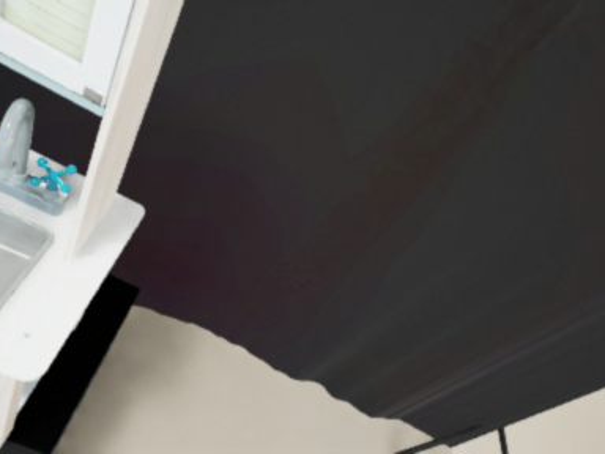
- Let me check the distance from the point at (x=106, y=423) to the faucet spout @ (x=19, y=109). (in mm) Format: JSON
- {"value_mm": 1010}
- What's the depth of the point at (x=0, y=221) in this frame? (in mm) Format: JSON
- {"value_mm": 584}
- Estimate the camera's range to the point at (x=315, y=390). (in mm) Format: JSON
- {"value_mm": 1610}
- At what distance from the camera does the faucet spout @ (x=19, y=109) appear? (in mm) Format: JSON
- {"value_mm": 475}
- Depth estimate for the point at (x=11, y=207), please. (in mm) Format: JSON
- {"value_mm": 585}
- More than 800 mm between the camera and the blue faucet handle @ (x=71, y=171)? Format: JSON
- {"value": false}
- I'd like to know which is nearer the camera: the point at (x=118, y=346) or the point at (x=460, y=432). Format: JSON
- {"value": "point at (x=118, y=346)"}
